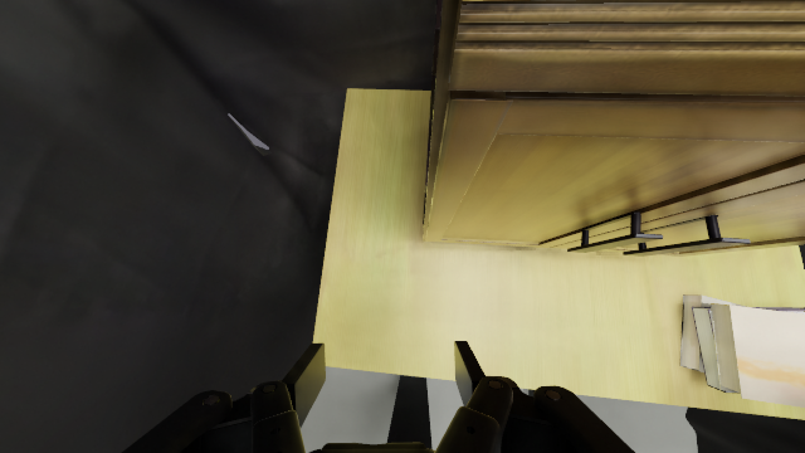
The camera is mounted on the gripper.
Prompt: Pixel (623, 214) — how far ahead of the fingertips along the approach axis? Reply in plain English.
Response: The remaining forward travel before the fingers are even with pixel (623, 214) is 188 mm.

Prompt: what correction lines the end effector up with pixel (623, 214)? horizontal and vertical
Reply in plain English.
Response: In the plane perpendicular to the gripper's axis, the tool must move to align with pixel (623, 214) by 283 mm to the right and 84 mm up.

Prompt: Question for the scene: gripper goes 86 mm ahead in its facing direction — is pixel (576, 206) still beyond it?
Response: Yep

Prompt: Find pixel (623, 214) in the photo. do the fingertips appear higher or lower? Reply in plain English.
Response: The fingertips are lower in the photo.

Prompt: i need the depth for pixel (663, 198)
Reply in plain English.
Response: Seen from the camera, pixel (663, 198) lies at a depth of 269 mm.

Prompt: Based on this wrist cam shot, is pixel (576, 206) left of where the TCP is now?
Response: Nope

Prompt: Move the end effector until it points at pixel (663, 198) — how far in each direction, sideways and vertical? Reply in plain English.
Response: In its own frame, the gripper should go toward pixel (663, 198) by 273 mm to the right and 99 mm up.

